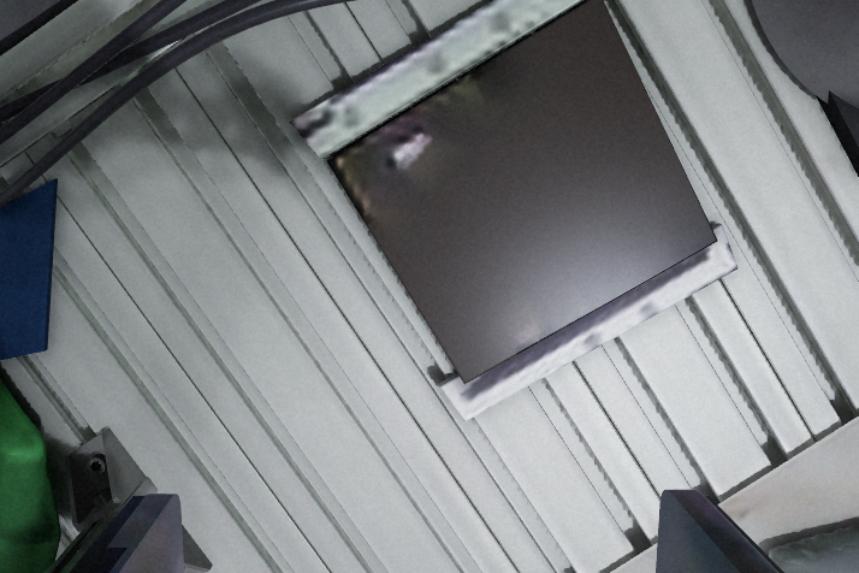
Robot, how far are your fingertips from the dark square panel @ (545,211)?
(A) 55.3 centimeters
(B) 24.4 centimeters
(C) 36.7 centimeters
(D) 16.2 centimeters
(B) 24.4 centimeters
how much left or right till im lined up with the dark cable
(A) 8.8 centimeters right
(B) 8.8 centimeters left
(B) 8.8 centimeters left
Is point (235,125) or point (626,30) nearer my end effector?
(A) point (235,125)
(B) point (626,30)
(A) point (235,125)
What is the depth gap between the gripper fingertips and the dark cable, along the approach direction only?
(A) 9.6 centimeters
(B) 20.5 centimeters
(C) 29.9 centimeters
(D) 14.0 centimeters
(D) 14.0 centimeters
Which way is point (516,361) from the fingertips, left or right, and how far?
(A) 6.0 centimeters left
(B) 6.0 centimeters right
(B) 6.0 centimeters right
In gripper-forward terms, how far away is point (516,361) from the tips?
(A) 10.9 centimeters
(B) 23.4 centimeters
(B) 23.4 centimeters
need the TCP aimed at the dark cable, camera frame up or down?
(A) down
(B) up
(B) up
